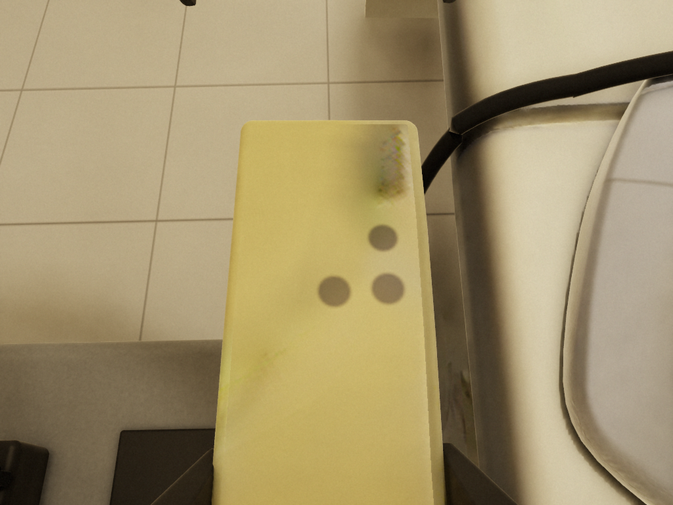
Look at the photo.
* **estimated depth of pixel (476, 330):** 17 centimetres
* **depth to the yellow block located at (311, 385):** 10 centimetres
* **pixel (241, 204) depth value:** 12 centimetres
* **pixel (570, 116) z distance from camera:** 19 centimetres
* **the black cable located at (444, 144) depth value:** 19 centimetres
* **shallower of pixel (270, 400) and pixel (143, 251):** pixel (270, 400)
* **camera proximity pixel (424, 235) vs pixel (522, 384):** pixel (424, 235)
